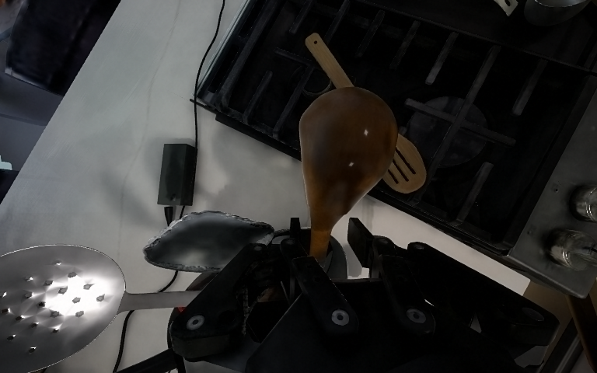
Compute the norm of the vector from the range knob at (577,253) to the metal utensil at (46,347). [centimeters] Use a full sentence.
The direct distance between the range knob at (577,253) and the metal utensil at (46,347) works out to 53.8 cm.
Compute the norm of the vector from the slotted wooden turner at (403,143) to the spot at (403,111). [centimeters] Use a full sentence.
The direct distance between the slotted wooden turner at (403,143) and the spot at (403,111) works out to 9.7 cm.
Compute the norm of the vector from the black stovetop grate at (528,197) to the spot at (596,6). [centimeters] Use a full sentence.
The direct distance between the black stovetop grate at (528,197) and the spot at (596,6) works out to 29.0 cm.
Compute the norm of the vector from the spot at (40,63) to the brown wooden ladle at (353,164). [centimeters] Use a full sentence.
The direct distance between the spot at (40,63) and the brown wooden ladle at (353,164) works out to 84.7 cm.
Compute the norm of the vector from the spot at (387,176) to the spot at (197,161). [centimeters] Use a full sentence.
The direct distance between the spot at (387,176) and the spot at (197,161) works out to 33.6 cm.
